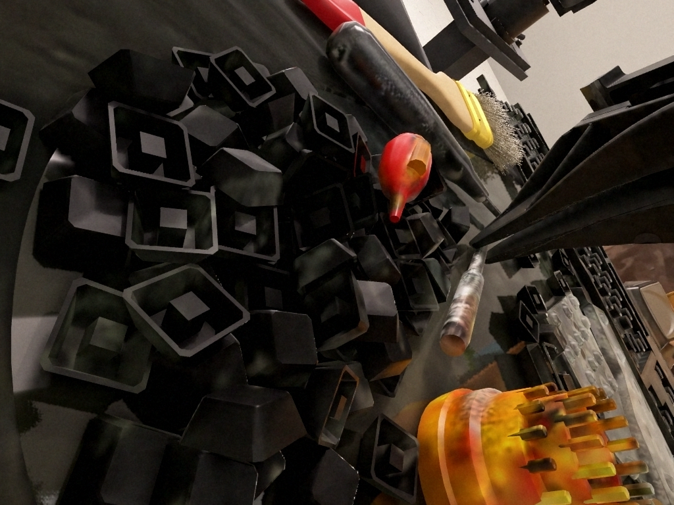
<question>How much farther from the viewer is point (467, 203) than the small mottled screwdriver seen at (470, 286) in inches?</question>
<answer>3.3 inches</answer>
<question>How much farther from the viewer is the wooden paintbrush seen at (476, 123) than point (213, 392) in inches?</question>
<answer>9.4 inches</answer>
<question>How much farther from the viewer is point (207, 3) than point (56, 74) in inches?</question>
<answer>2.4 inches</answer>
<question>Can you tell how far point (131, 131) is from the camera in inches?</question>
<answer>4.0 inches</answer>
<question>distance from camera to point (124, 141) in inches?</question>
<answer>4.0 inches</answer>
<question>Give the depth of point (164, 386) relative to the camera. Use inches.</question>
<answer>3.4 inches</answer>
